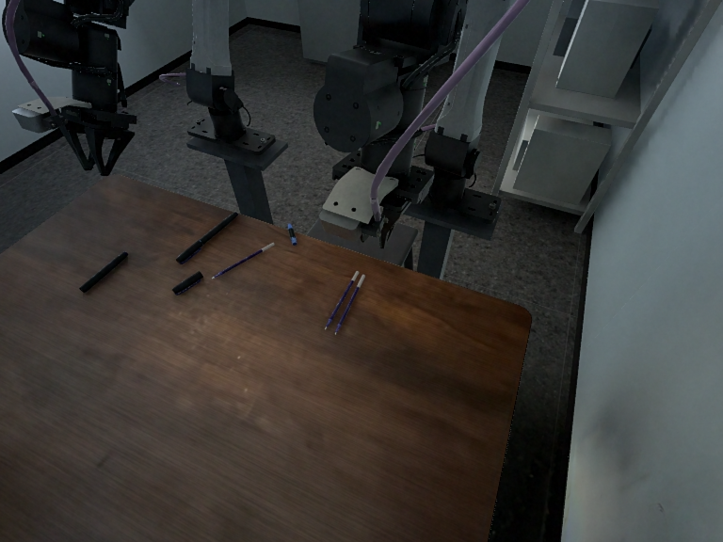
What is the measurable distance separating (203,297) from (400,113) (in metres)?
0.468

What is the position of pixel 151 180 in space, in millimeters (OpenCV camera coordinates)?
(-1085, -469, 2043)

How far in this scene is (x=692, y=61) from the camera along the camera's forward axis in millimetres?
1243

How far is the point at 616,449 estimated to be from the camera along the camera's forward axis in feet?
2.957

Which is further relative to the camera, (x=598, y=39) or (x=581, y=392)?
(x=598, y=39)

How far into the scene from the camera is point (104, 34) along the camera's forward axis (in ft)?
1.831

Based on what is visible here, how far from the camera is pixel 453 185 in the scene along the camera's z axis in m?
0.697

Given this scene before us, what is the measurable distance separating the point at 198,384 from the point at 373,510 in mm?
292

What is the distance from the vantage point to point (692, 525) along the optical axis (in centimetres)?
60.1

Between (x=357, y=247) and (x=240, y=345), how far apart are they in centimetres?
58.2

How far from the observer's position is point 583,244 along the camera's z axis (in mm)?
1755

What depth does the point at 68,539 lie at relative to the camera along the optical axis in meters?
0.449

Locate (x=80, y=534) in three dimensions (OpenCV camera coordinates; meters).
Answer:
(-0.321, 0.300, 0.452)

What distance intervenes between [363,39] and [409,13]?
0.191 feet

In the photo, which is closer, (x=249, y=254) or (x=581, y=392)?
(x=249, y=254)

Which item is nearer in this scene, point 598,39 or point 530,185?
point 598,39

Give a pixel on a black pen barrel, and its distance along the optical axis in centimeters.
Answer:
[88,283], 66.6 centimeters

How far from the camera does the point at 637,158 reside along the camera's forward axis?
1.454 m
